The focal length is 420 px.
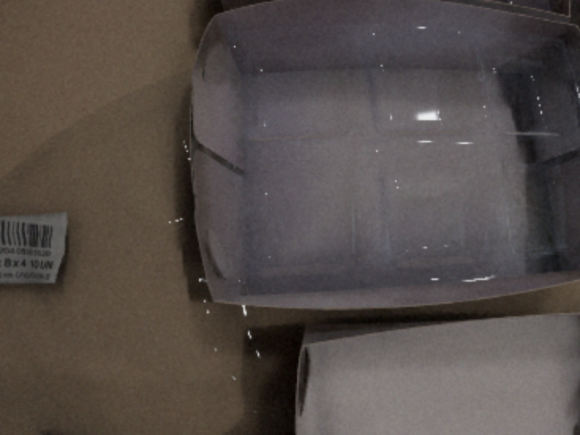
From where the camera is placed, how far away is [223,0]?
0.413 feet

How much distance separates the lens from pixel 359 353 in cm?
13.0

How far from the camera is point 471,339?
12.9 cm

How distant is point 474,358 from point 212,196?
0.330 feet

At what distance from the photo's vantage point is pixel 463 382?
0.127 m

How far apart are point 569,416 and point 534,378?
0.025m

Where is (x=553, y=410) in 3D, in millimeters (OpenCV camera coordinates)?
(97, 71, 122)

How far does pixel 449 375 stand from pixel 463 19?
119 mm

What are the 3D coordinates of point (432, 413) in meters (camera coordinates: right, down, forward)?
(0.048, 0.066, 0.126)

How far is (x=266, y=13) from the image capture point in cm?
11.9

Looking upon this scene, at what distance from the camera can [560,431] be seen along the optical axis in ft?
0.396

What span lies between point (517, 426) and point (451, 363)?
0.126 ft

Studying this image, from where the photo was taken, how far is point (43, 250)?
0.466 feet

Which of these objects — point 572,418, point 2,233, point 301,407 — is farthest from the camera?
point 2,233

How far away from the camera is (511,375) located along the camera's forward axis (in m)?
0.126

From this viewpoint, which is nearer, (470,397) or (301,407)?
(301,407)

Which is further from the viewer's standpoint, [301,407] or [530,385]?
[530,385]

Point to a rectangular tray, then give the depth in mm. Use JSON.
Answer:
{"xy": [506, 174], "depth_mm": 123}
